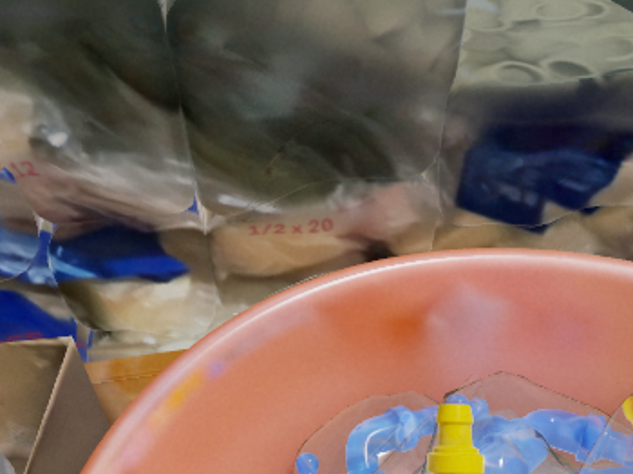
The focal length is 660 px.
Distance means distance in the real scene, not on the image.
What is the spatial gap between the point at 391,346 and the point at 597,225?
16.8 centimetres

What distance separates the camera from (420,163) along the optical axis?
1.276 feet

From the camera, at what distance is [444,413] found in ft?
0.904

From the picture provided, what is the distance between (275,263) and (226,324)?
0.110 m

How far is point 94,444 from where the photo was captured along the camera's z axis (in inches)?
13.50

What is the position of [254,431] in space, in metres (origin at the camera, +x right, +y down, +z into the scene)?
(-0.031, 0.097, 0.315)

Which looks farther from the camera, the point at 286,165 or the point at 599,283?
the point at 286,165

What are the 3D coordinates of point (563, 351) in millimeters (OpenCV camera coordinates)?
(128, 62, 351)

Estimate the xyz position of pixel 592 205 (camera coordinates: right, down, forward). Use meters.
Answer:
(0.163, -0.016, 0.417)

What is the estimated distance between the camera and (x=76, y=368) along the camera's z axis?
12.89 inches

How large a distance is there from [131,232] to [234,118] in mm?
90

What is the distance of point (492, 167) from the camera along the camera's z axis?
37.7 cm

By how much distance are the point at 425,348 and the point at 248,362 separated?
10.0 centimetres

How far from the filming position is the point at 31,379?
337 millimetres

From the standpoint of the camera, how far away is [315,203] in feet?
1.304

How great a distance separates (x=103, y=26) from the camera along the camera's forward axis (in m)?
0.271

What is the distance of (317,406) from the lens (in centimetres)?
33.8

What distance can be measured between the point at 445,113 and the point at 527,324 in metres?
0.123
